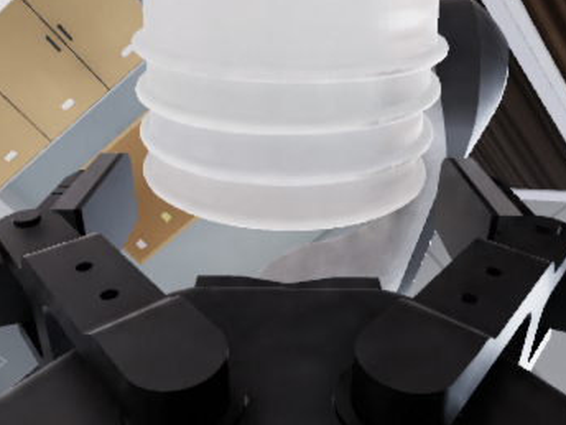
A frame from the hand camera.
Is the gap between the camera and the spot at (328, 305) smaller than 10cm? Yep
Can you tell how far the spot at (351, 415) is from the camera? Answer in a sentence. Relative to the camera, the spot at (351, 415) sits at a depth of 6.1cm.
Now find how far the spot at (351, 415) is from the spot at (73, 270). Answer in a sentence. The straight-line distance between the spot at (73, 270) and the spot at (351, 415) is 4.5cm.
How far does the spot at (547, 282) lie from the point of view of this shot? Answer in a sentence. The camera is separated from the spot at (547, 282) by 8.4cm.
